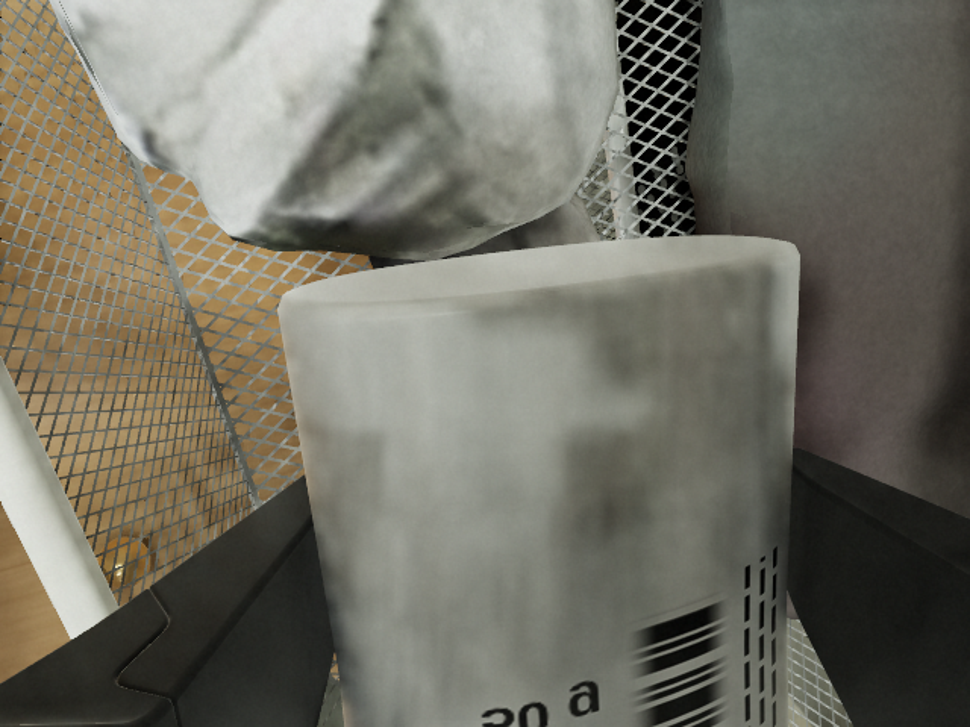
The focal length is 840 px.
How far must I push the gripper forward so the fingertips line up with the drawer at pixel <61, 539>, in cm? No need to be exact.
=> Approx. 6 cm.
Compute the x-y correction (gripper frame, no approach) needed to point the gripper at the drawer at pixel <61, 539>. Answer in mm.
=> Left by 95 mm, down by 43 mm.
